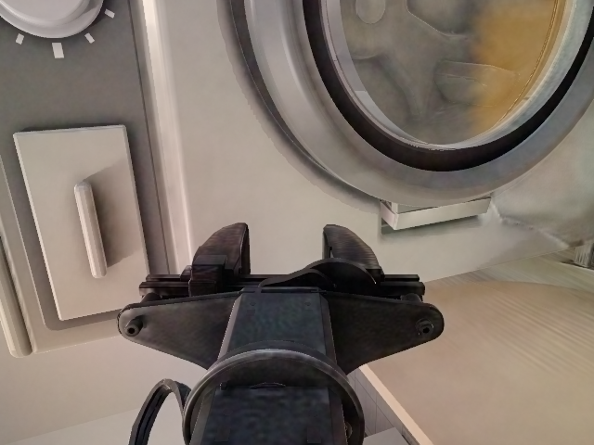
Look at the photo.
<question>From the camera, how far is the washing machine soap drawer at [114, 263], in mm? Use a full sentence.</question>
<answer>Seen from the camera, the washing machine soap drawer at [114, 263] lies at a depth of 236 mm.</answer>
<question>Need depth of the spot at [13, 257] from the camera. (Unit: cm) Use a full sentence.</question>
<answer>The estimated depth of the spot at [13, 257] from the camera is 22 cm.</answer>
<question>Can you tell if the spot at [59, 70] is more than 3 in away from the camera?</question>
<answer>Yes</answer>
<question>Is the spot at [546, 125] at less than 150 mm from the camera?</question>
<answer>No</answer>
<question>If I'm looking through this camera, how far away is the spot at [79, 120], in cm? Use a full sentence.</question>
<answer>Measured from the camera, the spot at [79, 120] is 21 cm away.</answer>
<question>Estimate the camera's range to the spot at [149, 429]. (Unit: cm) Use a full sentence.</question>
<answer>Relative to the camera, the spot at [149, 429] sits at a depth of 12 cm.</answer>
